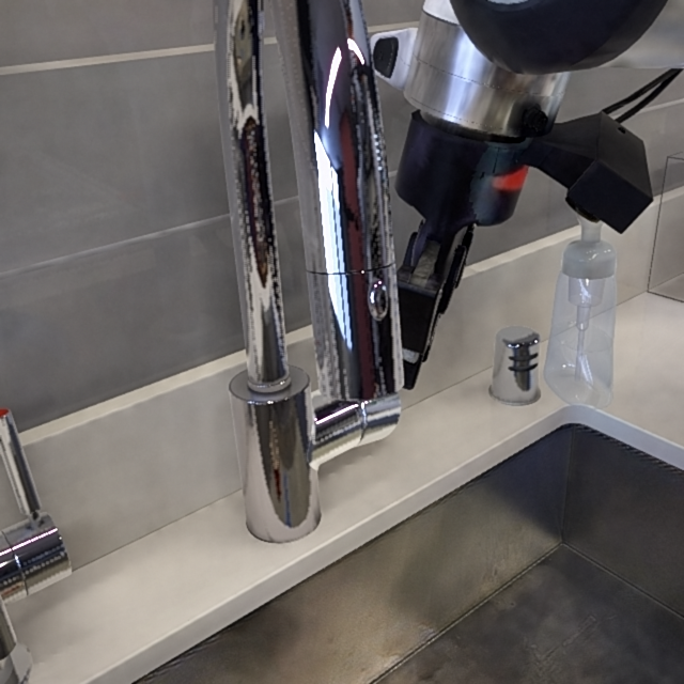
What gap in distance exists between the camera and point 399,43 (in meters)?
0.424

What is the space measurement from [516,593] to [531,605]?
0.017 meters

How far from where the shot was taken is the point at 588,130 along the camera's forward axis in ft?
1.375

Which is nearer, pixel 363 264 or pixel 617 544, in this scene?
pixel 363 264

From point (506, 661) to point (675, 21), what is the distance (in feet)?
1.659

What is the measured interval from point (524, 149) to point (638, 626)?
43.6cm

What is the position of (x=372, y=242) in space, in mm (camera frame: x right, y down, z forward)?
(9, -29, 209)

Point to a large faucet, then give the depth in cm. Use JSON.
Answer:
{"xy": [338, 241], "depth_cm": 20.7}

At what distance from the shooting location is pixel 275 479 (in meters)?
0.469

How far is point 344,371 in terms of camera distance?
0.715 ft

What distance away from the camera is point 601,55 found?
0.850ft

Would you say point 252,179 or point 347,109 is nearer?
point 347,109

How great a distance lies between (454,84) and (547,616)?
469 mm

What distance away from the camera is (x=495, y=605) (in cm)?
64.5

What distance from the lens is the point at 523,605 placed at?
2.119ft

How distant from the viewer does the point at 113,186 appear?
428 mm

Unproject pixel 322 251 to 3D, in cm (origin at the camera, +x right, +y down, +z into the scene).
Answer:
(-0.6, -2.6, 21.0)

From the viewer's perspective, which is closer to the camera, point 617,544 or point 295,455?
point 295,455

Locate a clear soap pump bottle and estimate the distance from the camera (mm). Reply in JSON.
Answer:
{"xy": [593, 306], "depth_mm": 584}
